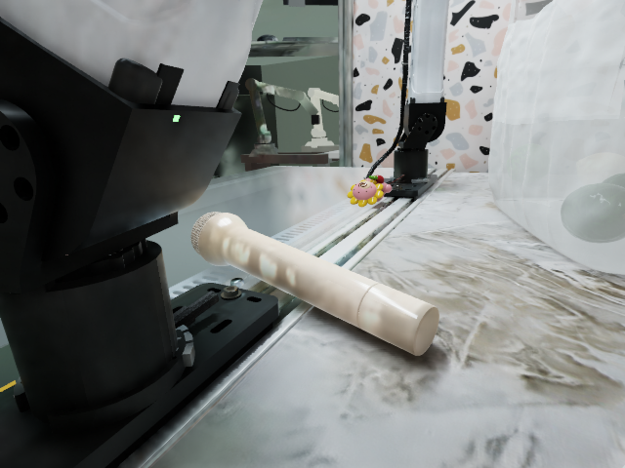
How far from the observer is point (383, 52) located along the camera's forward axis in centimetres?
94.7

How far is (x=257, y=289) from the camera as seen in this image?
28.7 centimetres

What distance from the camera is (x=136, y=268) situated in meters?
0.143

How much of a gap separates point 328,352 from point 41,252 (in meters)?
0.144

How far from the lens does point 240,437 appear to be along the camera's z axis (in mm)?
149

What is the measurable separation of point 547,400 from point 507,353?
0.114ft

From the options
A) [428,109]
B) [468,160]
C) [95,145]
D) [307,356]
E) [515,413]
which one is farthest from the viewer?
[468,160]

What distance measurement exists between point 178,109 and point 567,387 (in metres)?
0.205

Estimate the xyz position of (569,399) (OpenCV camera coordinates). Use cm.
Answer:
(11.7, 7.5, 16.2)

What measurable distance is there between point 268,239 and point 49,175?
0.611 feet

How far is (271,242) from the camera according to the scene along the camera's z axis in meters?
0.274

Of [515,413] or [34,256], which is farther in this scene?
[515,413]

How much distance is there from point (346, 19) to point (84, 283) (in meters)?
1.032

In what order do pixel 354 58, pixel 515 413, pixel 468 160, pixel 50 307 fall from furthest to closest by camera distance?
1. pixel 354 58
2. pixel 468 160
3. pixel 515 413
4. pixel 50 307

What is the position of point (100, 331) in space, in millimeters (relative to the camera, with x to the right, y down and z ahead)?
(-80, 37, 135)

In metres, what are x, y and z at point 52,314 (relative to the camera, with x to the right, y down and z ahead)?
(-0.093, 0.029, 0.127)

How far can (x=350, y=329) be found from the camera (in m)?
0.224

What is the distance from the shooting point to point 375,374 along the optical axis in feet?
0.600

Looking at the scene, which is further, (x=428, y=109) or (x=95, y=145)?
(x=428, y=109)

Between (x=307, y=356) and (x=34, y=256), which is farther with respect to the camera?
(x=307, y=356)

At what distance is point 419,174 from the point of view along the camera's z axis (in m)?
0.651

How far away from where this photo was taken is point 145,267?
0.146 m

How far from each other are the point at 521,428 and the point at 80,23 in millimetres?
205
